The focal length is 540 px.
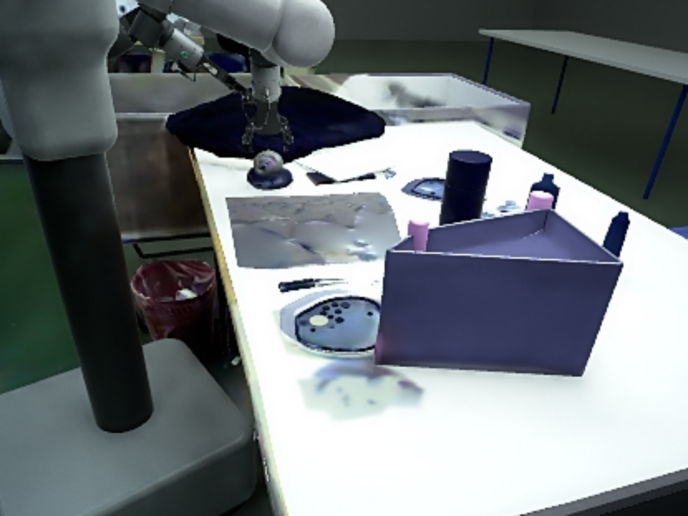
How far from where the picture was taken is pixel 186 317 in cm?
168.7

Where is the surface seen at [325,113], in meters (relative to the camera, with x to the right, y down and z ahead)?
(-0.055, -0.424, 1.632)

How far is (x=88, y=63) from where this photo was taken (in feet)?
2.716

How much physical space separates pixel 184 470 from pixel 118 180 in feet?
3.116

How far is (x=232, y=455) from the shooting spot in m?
1.157

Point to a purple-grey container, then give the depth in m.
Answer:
(476, 297), 0.659 m

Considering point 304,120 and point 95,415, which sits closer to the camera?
point 95,415

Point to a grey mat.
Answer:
[279,244]

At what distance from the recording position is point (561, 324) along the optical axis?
674mm

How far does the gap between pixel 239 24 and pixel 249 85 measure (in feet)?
5.291

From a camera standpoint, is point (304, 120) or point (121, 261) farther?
point (304, 120)

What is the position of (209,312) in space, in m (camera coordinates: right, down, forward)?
(-0.447, 0.185, 1.764)

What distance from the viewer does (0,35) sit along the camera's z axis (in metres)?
0.722

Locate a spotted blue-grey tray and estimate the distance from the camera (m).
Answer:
(355, 339), 0.758 m

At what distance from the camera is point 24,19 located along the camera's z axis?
2.391ft

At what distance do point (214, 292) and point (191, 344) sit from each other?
19.2cm

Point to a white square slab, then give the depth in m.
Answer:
(330, 168), 1.372 m

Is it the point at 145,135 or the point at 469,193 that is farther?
the point at 145,135

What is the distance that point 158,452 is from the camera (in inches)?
44.36

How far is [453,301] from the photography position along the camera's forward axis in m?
0.662

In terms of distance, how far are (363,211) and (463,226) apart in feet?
1.553
